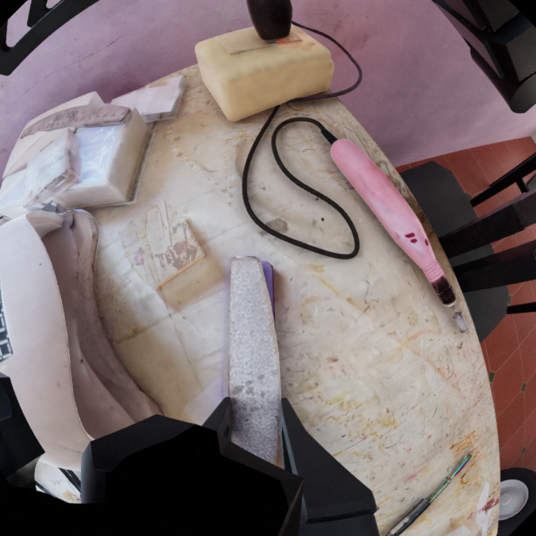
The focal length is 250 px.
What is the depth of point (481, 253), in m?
0.61
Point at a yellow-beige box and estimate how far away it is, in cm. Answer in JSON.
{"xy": [260, 67], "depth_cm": 13.3}
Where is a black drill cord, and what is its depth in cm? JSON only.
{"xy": [316, 250], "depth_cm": 15.4}
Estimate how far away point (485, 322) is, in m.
0.57
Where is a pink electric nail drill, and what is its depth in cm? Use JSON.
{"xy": [361, 179], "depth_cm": 14.9}
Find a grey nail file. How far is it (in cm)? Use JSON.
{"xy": [252, 326], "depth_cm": 12.4}
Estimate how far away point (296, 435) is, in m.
0.08
